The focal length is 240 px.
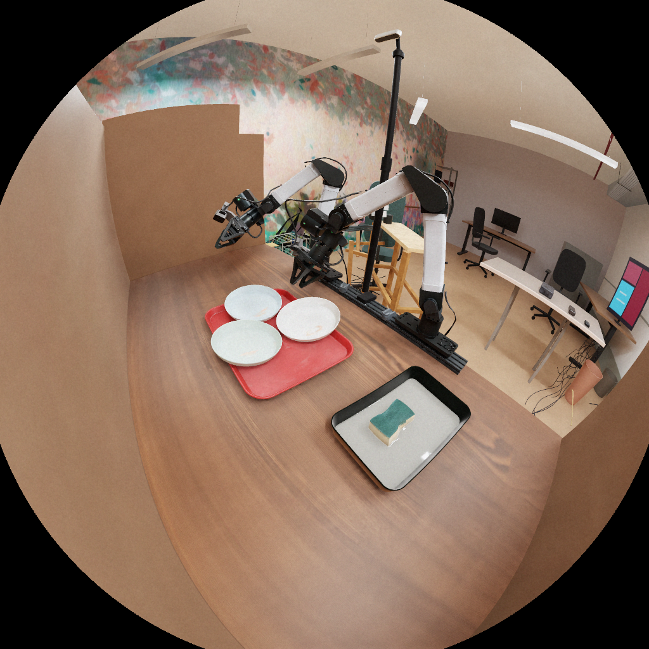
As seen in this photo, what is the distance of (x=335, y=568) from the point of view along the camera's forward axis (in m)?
0.223

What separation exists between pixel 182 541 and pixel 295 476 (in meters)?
0.239

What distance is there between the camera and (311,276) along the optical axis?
971mm

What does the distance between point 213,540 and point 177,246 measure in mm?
1179

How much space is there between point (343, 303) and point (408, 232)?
97.6 cm

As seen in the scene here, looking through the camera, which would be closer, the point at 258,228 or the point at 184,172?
the point at 184,172

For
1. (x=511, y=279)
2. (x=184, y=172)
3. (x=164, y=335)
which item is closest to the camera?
(x=164, y=335)

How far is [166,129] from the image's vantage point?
0.640 meters

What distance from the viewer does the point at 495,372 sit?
63.74 inches

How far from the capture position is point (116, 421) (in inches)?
11.57

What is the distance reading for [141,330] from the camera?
617 millimetres

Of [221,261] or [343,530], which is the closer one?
[343,530]

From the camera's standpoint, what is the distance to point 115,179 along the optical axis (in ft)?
2.006

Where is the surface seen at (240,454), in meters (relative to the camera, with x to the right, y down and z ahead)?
(-0.154, 0.238, 0.375)

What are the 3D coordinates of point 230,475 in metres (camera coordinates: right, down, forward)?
(-0.165, 0.265, 0.337)

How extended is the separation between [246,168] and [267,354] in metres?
1.009

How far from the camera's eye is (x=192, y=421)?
1.350 ft
